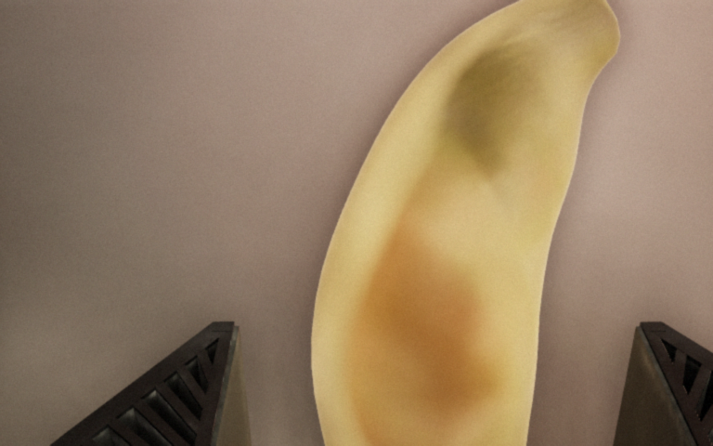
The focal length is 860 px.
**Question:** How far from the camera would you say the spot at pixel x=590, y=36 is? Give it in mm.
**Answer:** The spot at pixel x=590, y=36 sits about 89 mm away.

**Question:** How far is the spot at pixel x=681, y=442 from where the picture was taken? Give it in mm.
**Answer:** Maybe 88 mm.

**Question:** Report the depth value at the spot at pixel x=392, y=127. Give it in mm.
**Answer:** Looks like 96 mm.

